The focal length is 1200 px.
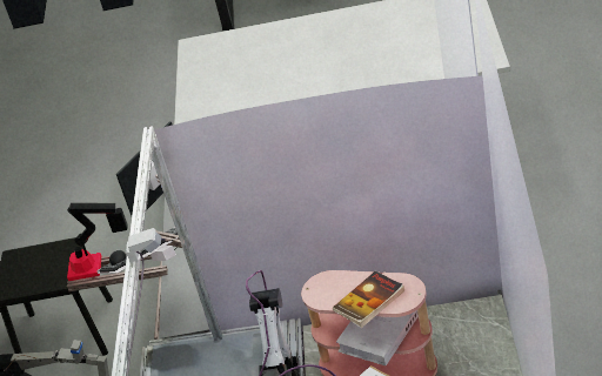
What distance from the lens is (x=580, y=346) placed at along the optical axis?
4.89 meters

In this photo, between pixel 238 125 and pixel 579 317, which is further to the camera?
pixel 579 317

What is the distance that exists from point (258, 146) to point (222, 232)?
36.2 centimetres

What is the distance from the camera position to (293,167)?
388.9 centimetres

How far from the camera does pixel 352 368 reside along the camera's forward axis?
3.98 meters

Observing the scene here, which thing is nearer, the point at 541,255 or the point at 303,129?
the point at 541,255

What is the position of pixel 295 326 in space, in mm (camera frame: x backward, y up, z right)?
(-4235, -487, -19)

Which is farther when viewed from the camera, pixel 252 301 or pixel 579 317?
pixel 579 317

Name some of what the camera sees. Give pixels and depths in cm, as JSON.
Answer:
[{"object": "book", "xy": [369, 307], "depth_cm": 368.8}]

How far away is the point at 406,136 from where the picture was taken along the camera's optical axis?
3802 mm

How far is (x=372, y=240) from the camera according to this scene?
13.297ft

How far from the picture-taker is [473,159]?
3.84 metres

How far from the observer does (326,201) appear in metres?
3.96

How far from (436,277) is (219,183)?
2.748 feet

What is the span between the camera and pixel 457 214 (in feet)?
13.06

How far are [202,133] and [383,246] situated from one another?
29.32 inches

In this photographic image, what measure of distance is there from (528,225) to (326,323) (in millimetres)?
1261

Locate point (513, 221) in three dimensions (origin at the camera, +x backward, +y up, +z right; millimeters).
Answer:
(-3317, -92, 586)
